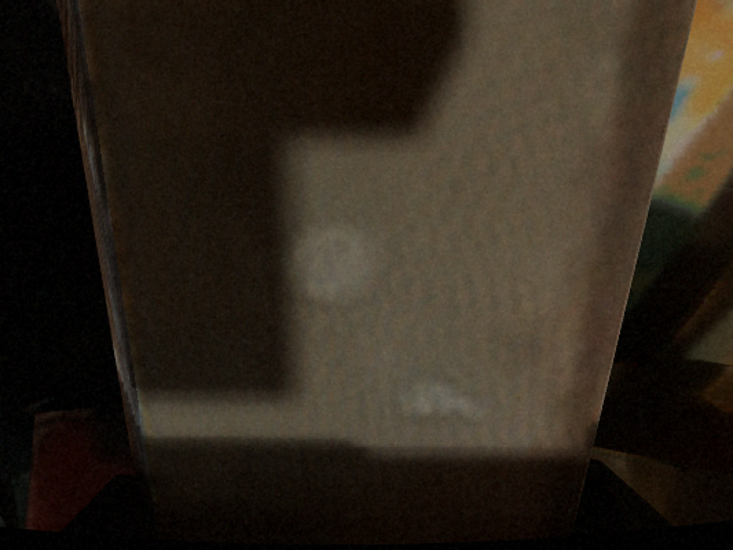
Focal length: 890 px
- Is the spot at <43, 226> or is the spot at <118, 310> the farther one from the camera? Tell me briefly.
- I'd go with the spot at <43, 226>.
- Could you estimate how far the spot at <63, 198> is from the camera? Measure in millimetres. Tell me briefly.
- 243 millimetres.
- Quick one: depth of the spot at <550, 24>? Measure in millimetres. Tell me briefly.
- 84 millimetres, roughly.
